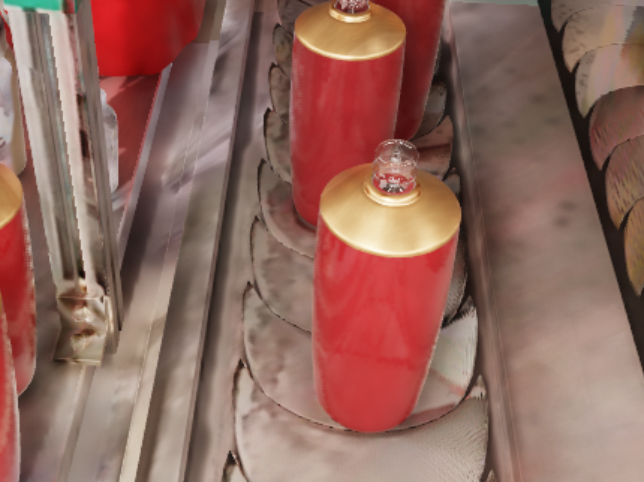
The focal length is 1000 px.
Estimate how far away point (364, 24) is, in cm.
68.4
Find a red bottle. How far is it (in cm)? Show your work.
Location: (328, 139)
Endpoints: (290, 95), (398, 104)
Apparent span = sqrt((398 - 290)**2 + (104 - 95)**2) = 108 px
Actual span ~ 7.8 cm
Distance from the camera = focal length * actual span / apparent span = 1000 * 7.8 / 108 = 72.2 cm
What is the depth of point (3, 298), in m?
0.62
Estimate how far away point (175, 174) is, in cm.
93.4
